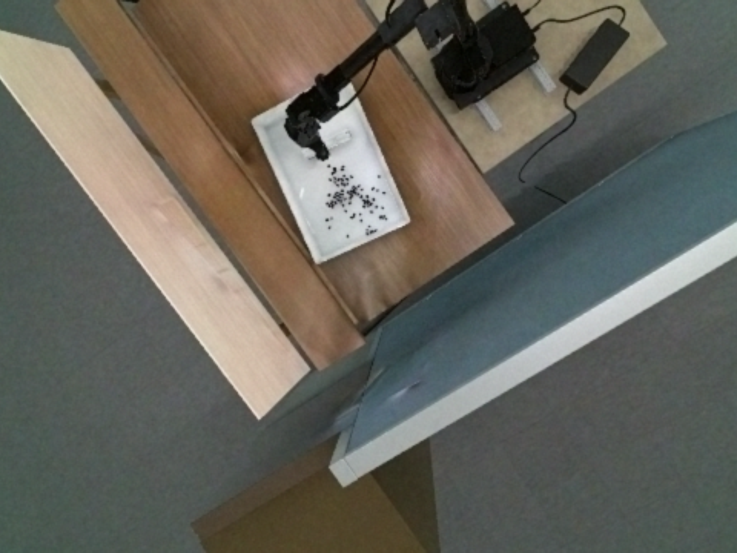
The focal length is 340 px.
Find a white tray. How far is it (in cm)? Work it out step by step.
Pixel: (304, 194)
Edges: (282, 191), (379, 147)
Size in pixels = sqrt((379 - 282)^2 + (191 - 147)^2) = 107 px
Actual size ≈ 25.7 cm
Depth = focal length * actual size / size in pixels = 340 * 25.7 / 107 = 81.7 cm
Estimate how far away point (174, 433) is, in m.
1.830
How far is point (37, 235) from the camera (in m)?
1.794
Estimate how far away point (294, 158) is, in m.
0.849
